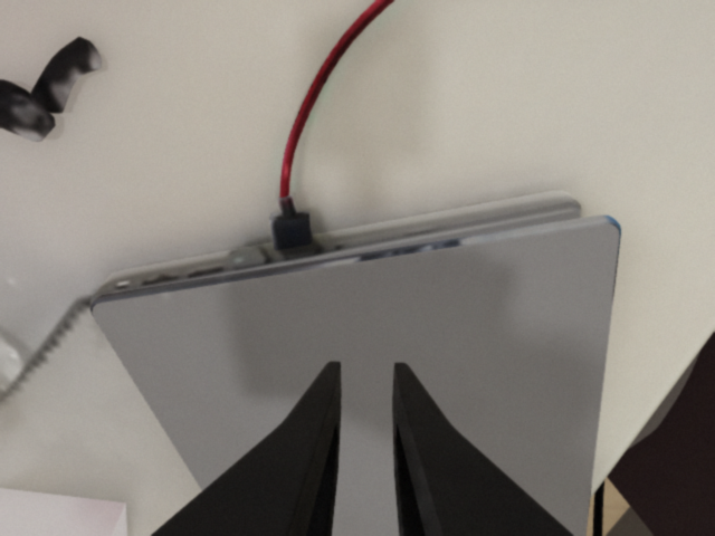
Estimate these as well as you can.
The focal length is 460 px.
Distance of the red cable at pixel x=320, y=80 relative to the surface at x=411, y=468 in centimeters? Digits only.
13.3
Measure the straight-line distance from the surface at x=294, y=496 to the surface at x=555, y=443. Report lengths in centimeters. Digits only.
19.8
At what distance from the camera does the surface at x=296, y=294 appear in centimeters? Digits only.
17.7
